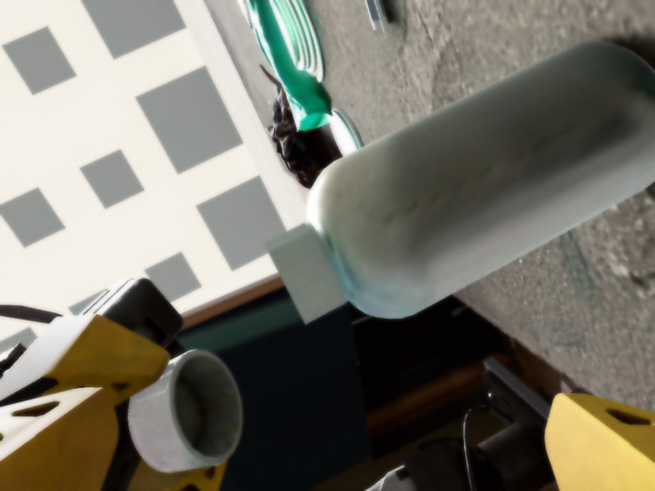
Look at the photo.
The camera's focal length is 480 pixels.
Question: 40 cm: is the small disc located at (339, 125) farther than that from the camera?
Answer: Yes

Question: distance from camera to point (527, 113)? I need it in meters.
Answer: Roughly 0.181 m

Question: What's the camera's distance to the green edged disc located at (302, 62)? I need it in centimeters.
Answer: Roughly 62.9 cm

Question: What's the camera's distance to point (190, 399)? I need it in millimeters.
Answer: Roughly 215 mm

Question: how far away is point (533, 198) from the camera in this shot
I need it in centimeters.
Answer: Roughly 17.9 cm

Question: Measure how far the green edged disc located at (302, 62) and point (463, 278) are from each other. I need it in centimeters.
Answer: Roughly 51.7 cm

